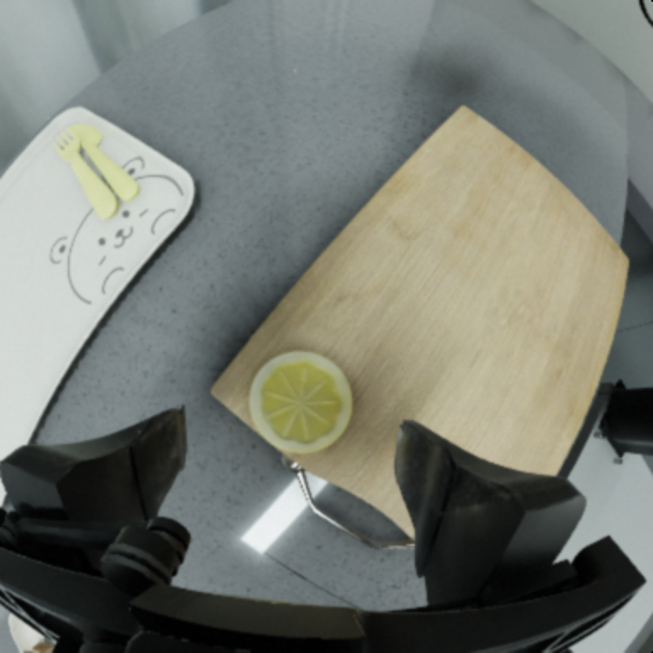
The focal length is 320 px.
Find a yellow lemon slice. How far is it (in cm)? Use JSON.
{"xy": [298, 385], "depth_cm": 17.4}
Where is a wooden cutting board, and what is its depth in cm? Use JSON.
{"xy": [490, 272], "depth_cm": 19.7}
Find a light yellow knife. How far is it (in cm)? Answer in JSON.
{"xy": [118, 177], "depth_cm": 20.4}
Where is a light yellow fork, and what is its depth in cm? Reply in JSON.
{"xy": [99, 193], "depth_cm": 19.8}
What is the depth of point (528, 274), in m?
0.20
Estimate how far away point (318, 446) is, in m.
0.17
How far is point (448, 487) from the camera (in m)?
0.07
